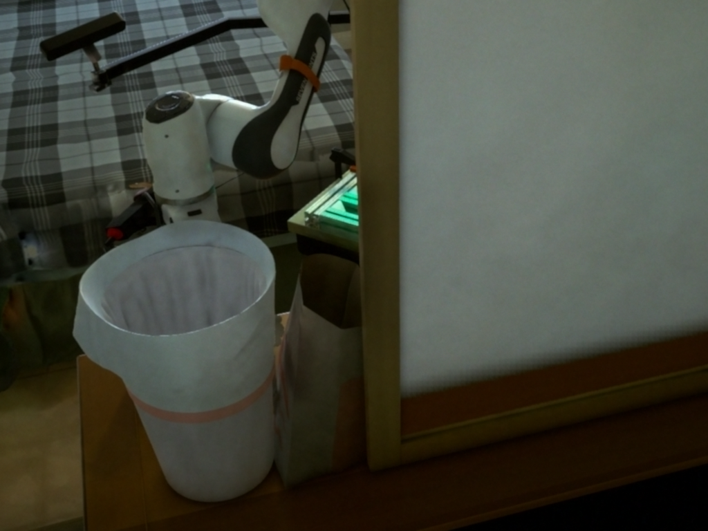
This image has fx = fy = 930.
between point (286, 275) and point (155, 308) which is further from camera
Point (286, 275)

What's the depth of the white container at (216, 415) in this frame?
1.18 m

Determine whether point (48, 496) is positioned at a distance of less than 1 m from the camera. Reply YES or NO.
NO

What margin of depth does point (102, 464) have over point (689, 112)?
0.27 m

How far is point (689, 112) from the white container at (216, 415)?
0.68 m

the depth at point (119, 251)?
1.22 m

Tell me the distance from the viewpoint to point (445, 328).
1.19 m

